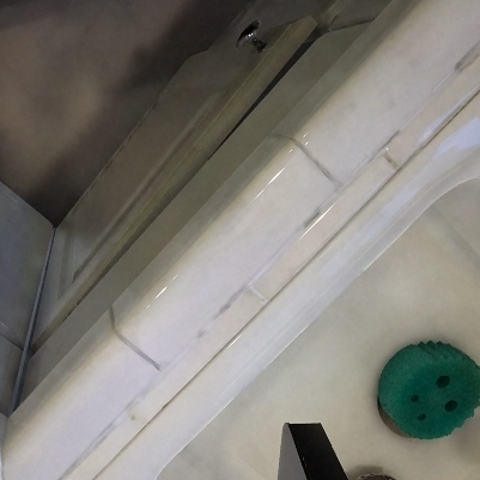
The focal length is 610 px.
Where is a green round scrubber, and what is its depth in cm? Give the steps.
Location: (413, 401)
Endpoints: (394, 421), (466, 355)
Span in the image = √((466 - 394)² + (421 - 355)²) = 98 px
Physical span ≈ 9.7 cm
Distance = focal length × physical span / span in the image = 610 × 9.7 / 98 = 60.4 cm
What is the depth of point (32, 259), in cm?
87.0
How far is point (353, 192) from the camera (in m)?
0.36
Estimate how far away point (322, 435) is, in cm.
10.1
